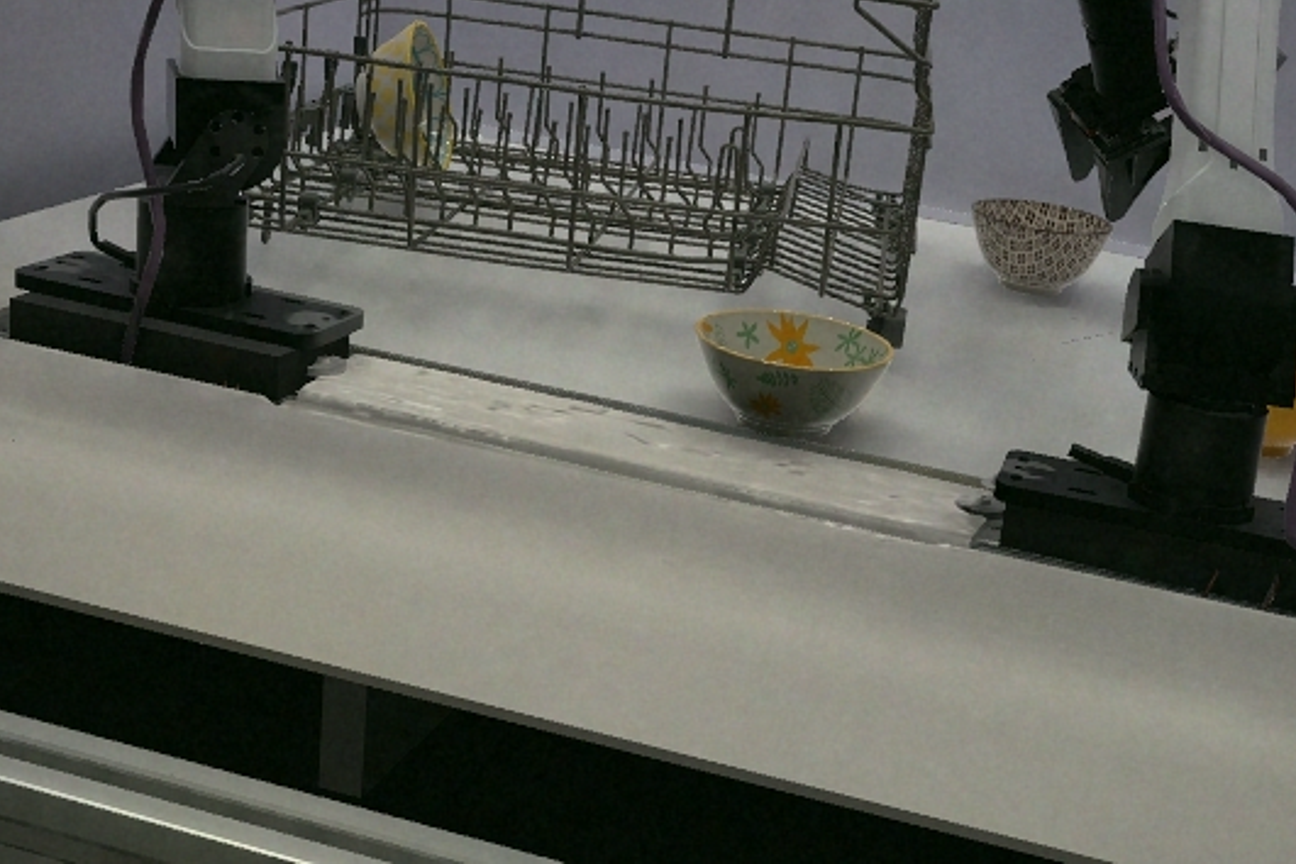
Measured across, the brown patterned bowl seen at (1009,233) comes to 0.3 feet.
The distance between the camera and the grey metal dish rack comes out to 5.2 feet.
The distance of the brown patterned bowl seen at (1009,233) from the grey metal dish rack seen at (887,213) is about 0.4 feet.
